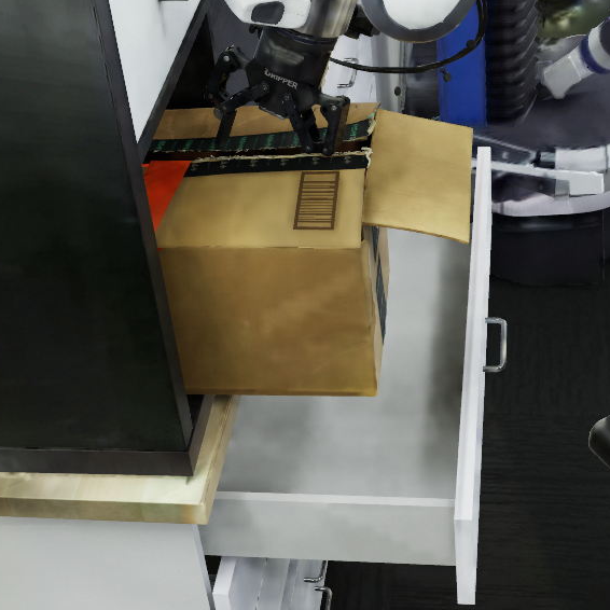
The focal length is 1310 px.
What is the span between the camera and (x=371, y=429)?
1687mm

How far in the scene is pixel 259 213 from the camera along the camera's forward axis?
4.347ft

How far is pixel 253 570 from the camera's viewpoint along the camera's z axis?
1676mm

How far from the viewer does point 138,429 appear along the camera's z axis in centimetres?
139.3

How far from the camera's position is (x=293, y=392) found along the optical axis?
1.45 meters

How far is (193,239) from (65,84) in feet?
0.80

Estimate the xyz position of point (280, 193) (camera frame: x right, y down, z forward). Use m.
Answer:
(-0.025, -0.113, 1.333)

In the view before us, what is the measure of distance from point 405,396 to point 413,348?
9.8 cm

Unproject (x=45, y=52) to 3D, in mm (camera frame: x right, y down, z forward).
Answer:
(-224, -218, 1125)

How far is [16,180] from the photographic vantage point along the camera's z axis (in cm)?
121.2

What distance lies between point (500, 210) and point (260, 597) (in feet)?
4.37

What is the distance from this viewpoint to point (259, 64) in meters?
1.33

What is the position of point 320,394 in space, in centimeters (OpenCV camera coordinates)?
(1.7, 9.9, 145.1)

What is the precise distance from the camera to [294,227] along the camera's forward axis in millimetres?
1308

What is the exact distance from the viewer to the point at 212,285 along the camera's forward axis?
135.2 cm
